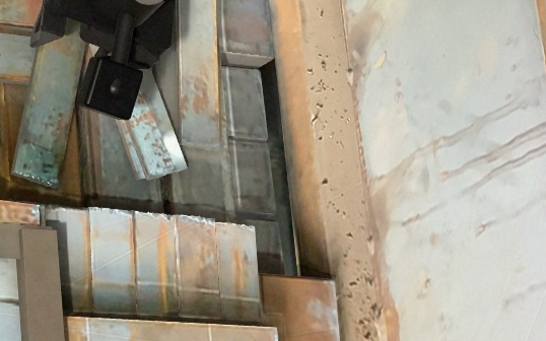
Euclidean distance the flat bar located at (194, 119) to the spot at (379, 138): 18 cm
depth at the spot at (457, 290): 165 cm
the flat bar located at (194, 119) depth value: 169 cm
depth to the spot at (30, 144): 159 cm
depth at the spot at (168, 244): 156 cm
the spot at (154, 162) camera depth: 165 cm
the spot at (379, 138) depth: 176 cm
